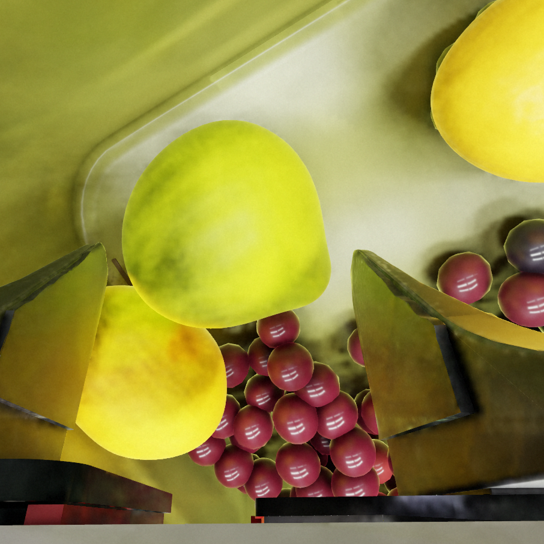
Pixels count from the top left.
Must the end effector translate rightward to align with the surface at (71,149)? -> no
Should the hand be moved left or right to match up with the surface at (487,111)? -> right
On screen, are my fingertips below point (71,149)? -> yes
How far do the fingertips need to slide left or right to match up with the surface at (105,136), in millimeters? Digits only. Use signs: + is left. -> 58
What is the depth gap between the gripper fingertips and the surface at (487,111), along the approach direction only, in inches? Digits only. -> 0.4
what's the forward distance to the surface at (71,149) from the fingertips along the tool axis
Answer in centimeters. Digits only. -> 5.3
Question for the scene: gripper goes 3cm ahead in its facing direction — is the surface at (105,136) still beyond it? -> yes
